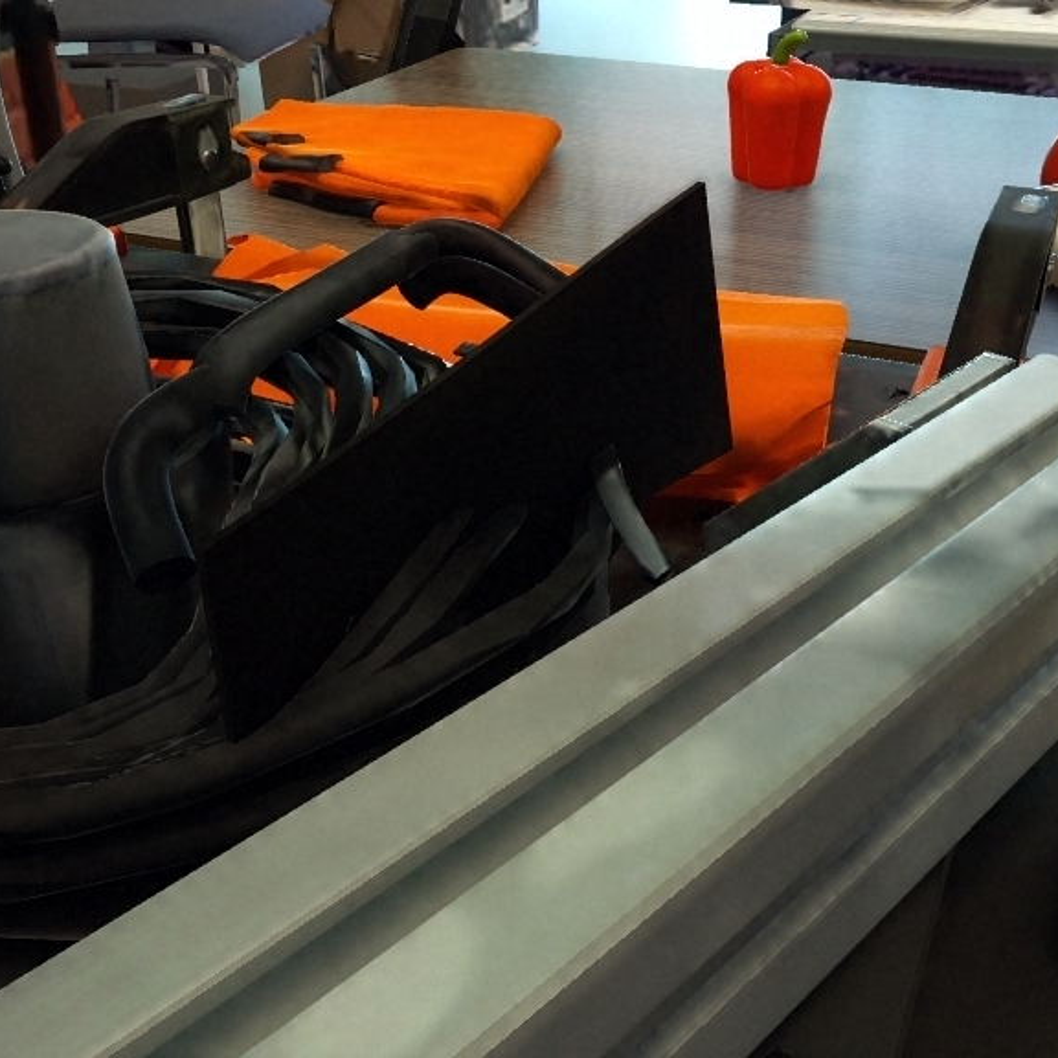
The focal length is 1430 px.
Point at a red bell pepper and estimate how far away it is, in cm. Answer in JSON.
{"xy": [774, 98], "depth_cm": 67.1}
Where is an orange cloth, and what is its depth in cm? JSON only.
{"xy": [445, 173], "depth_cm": 65.7}
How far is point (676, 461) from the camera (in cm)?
25.7
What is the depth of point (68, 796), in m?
0.18
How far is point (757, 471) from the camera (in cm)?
28.4
